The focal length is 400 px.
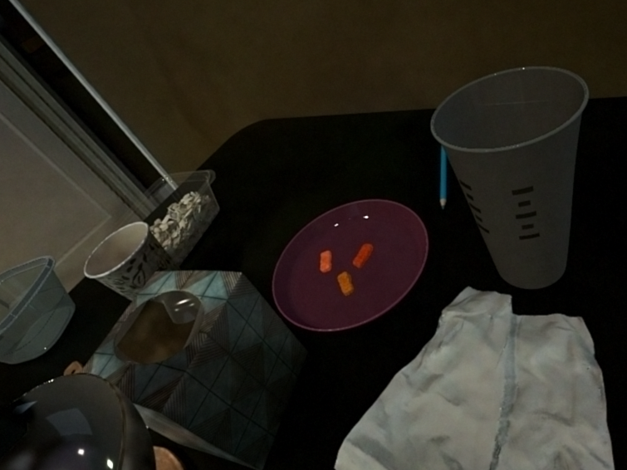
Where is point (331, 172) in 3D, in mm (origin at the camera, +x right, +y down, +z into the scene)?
(31, -101, 630)

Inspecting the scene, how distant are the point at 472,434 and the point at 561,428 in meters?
0.059

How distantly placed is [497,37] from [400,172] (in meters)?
0.213

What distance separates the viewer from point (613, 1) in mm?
401

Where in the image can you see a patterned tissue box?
[230, 392]

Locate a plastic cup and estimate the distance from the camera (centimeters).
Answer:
(525, 142), 22.6 centimeters

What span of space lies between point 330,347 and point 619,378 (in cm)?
23.9

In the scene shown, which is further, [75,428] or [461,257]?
[461,257]

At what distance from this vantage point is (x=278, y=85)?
2.659 feet

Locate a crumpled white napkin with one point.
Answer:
[510, 417]

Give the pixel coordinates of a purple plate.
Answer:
(374, 289)

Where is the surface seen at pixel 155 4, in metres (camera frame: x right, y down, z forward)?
(-0.326, -0.481, 0.838)

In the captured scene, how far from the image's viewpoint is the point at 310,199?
0.603 meters

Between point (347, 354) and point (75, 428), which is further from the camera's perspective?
point (347, 354)

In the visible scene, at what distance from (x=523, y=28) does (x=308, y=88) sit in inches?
15.84

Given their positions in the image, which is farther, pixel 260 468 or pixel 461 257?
pixel 461 257

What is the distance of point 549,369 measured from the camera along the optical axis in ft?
0.969

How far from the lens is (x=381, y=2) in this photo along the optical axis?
0.553 m

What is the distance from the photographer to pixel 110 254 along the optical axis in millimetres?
541

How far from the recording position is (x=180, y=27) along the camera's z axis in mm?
849

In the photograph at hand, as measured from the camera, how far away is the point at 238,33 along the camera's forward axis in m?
0.764
